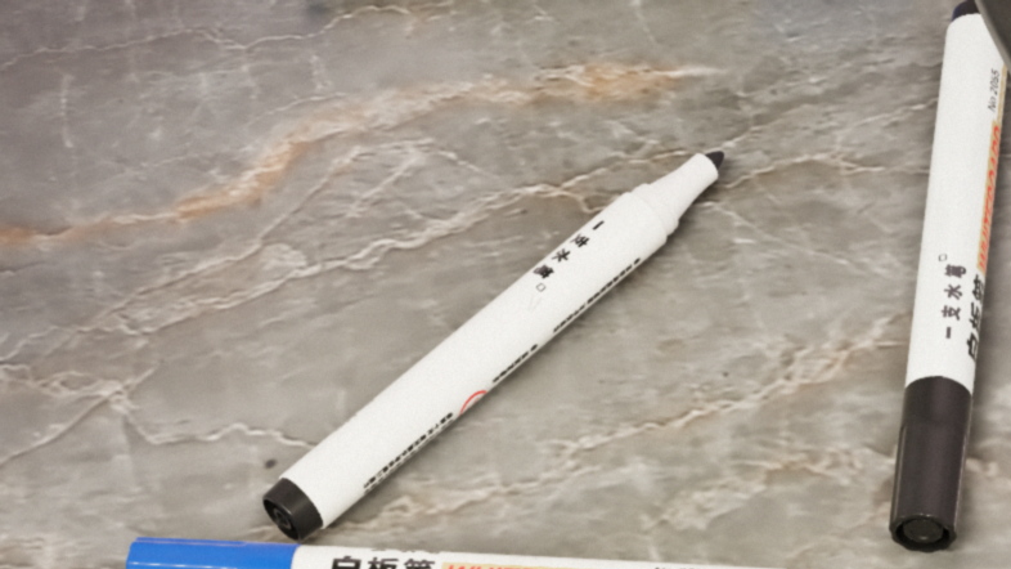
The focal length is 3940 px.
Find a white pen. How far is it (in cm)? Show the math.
Pixel: (425, 397)
Endpoints: (478, 313), (520, 364)
Size in pixels = sqrt((520 - 478)**2 + (364 - 313)**2) = 66 px
Physical size ~ 1.4 cm
Distance from the camera = focal length * physical size / size in pixels = 3940 * 1.4 / 66 = 83.6 cm
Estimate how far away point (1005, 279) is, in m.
0.82
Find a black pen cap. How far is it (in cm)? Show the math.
Pixel: (947, 420)
Endpoints: (920, 552), (940, 377)
Size in pixels = sqrt((940 - 920)**2 + (552 - 377)**2) = 176 px
Physical size ~ 3.6 cm
Distance from the camera = focal length * physical size / size in pixels = 3940 * 3.6 / 176 = 80.6 cm
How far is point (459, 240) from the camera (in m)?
0.84
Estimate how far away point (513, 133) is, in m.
0.86
